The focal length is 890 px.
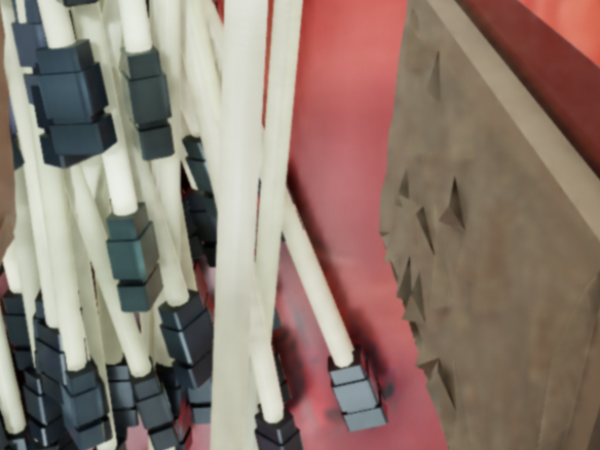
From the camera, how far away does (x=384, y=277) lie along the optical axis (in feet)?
0.771

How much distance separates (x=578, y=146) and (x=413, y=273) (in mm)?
24

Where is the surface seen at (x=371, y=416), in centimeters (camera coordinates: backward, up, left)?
(-24.2, -4.9, -1.8)

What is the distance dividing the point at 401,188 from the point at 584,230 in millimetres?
31

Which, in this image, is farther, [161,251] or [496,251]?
[161,251]

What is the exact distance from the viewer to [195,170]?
0.201 m

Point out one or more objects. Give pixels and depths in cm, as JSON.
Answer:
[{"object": "white rod", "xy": [250, 21], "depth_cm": 9.8}]

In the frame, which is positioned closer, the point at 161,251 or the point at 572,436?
the point at 572,436

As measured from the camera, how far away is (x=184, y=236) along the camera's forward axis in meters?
0.209

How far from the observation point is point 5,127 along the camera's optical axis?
6.6cm

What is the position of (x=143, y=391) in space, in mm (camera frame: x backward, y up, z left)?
(-214, -39, 37)

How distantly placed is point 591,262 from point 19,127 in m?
0.158

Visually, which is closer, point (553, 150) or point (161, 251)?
point (553, 150)

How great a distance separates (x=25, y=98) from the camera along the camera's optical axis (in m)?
0.172

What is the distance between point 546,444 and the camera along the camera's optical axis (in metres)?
0.040

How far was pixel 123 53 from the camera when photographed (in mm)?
166

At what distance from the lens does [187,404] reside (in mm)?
246

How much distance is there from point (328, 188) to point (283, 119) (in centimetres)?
3.2
